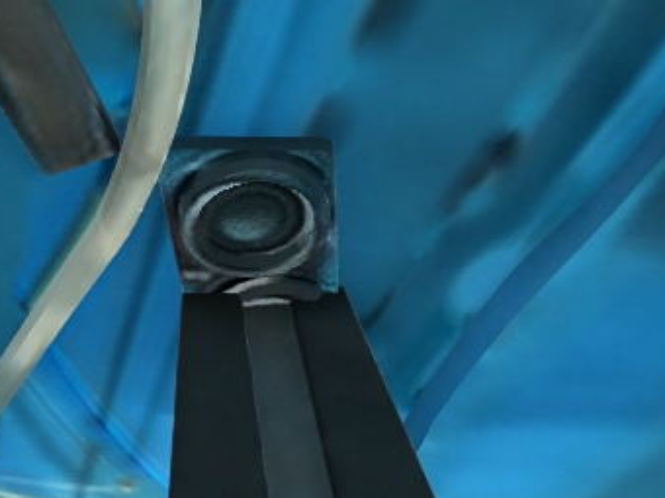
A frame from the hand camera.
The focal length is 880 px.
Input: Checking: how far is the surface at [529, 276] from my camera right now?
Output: 3.8 inches
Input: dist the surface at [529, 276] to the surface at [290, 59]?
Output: 1.4 inches
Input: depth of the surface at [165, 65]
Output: 2.6 inches
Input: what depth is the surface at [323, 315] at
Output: 3.7 inches
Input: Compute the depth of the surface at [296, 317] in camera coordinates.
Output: 3.7 inches
